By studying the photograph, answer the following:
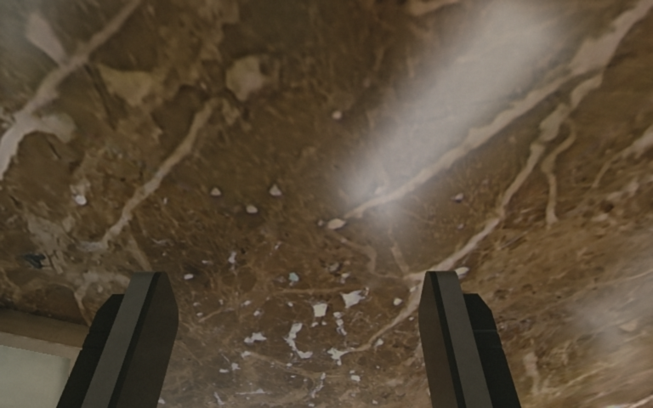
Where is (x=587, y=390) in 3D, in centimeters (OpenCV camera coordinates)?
(13.7, 9.8, 26.8)

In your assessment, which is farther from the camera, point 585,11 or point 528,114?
point 528,114

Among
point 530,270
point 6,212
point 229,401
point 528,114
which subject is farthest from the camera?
point 229,401

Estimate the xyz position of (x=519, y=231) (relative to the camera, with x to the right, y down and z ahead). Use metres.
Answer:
(0.073, 0.010, 0.190)

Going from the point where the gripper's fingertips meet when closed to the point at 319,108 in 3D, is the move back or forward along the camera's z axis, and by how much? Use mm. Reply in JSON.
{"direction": "forward", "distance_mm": 25}

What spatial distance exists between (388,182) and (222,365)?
0.444 feet

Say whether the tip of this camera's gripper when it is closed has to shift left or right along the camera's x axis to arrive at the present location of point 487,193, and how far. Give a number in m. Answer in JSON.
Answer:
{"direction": "right", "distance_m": 0.064}

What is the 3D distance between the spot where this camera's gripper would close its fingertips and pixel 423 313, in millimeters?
32

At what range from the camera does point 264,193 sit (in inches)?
6.99

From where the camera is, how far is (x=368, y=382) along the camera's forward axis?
26.1 centimetres

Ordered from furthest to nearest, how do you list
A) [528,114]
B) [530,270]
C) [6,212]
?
[530,270]
[6,212]
[528,114]

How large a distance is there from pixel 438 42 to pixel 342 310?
124mm

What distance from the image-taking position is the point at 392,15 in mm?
137

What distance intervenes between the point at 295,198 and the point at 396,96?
0.05 meters

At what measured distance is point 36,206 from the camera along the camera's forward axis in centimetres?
18.1

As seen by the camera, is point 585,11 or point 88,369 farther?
point 585,11

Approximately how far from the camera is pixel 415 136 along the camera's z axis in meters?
0.16

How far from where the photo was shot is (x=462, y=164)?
0.17 m

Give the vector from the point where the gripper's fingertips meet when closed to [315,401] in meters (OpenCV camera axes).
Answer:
(0.002, 0.083, 0.143)

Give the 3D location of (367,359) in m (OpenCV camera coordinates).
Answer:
(0.020, 0.076, 0.247)

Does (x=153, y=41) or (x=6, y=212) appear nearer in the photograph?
(x=153, y=41)

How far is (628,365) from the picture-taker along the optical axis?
0.25 m

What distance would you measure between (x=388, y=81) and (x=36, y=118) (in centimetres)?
10.9

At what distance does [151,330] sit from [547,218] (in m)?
0.14

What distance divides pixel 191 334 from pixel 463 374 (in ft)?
0.53

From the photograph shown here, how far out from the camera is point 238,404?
275 millimetres

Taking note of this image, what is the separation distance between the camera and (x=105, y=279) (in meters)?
0.21
